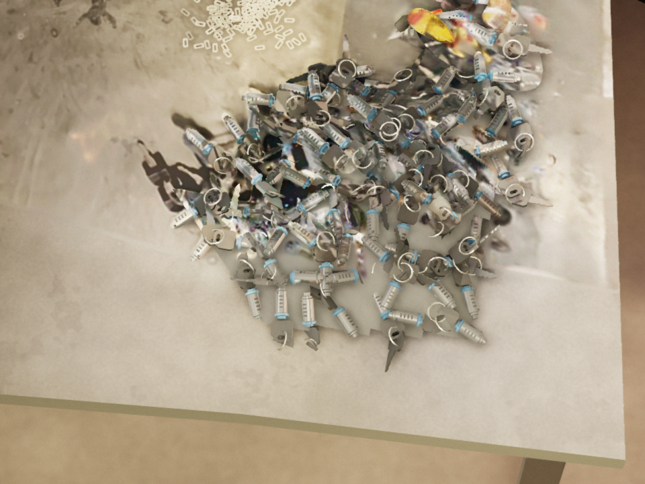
The point at (418, 78) lies at roughly 2.5m from the camera.
Relative to the camera, the point at (28, 294) sits at a depth of 2.4m.
A straight line from the point at (254, 355) to the point at (98, 320) would be 0.2m long.
The z-distance from the camera to the point at (136, 197) is 2.4m.
Relative to the camera, the point at (98, 320) sits at a depth of 2.3m.
